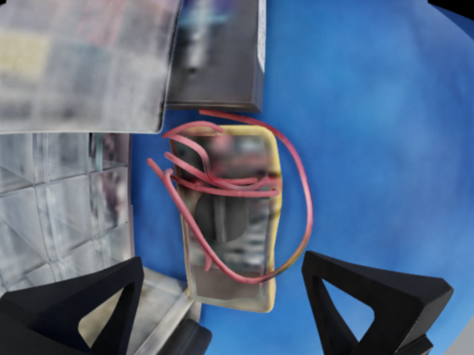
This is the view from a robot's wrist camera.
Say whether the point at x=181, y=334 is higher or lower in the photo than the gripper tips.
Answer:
In the photo, the point at x=181, y=334 appears lower than the gripper tips.
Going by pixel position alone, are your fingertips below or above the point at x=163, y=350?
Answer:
In the frame, the fingertips are above the point at x=163, y=350.
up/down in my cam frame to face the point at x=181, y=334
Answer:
From the wrist cam's viewpoint, getting the tool on the point at x=181, y=334 means going down.
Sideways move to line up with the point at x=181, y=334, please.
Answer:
The left/right displacement of the point at x=181, y=334 relative to the tool tip is 4.3 centimeters left.
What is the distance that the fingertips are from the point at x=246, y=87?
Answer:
The point at x=246, y=87 is located 11.1 centimeters from the end effector's fingertips.
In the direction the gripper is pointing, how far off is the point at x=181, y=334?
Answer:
Projected onto the approach axis, the distance from the fingertips to the point at x=181, y=334 comes to 5.2 centimeters.
